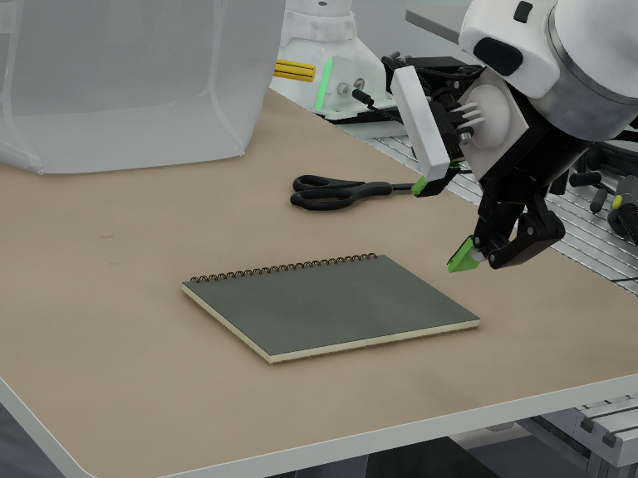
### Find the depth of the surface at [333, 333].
118 cm

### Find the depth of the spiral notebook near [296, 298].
124 cm

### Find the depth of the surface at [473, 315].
125 cm

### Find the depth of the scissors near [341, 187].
150 cm

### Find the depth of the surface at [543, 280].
137 cm

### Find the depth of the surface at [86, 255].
128 cm

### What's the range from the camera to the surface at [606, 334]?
128 cm

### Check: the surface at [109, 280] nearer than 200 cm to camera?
Yes

